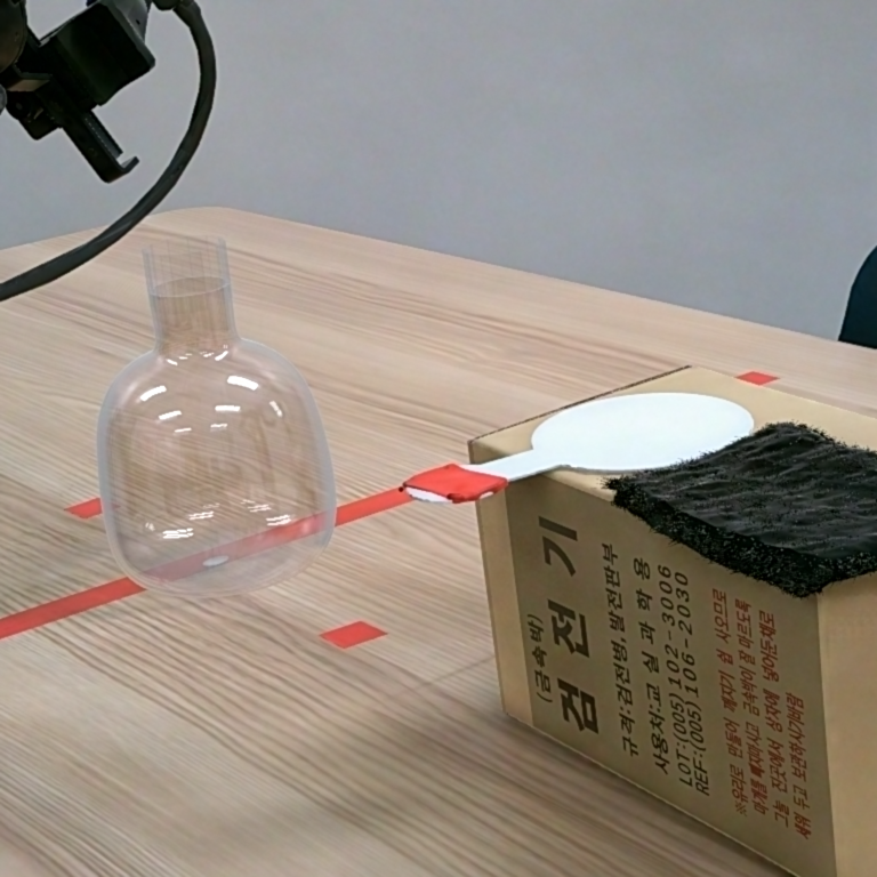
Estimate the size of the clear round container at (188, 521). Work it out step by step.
Physical span: about 14.6 cm
Edges: (181, 236), (232, 594)
Apparent span = sqrt((232 - 181)^2 + (594 - 236)^2) = 362 px
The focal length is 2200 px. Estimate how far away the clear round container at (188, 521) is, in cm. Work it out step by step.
Distance = focal length * physical span / apparent span = 2200 * 14.6 / 362 = 88.7 cm
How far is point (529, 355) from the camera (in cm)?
118.1
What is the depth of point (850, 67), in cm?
163.5
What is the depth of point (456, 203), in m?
1.660
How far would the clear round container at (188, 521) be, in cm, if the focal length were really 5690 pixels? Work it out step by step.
Distance = focal length * physical span / apparent span = 5690 * 14.6 / 362 = 229.5 cm
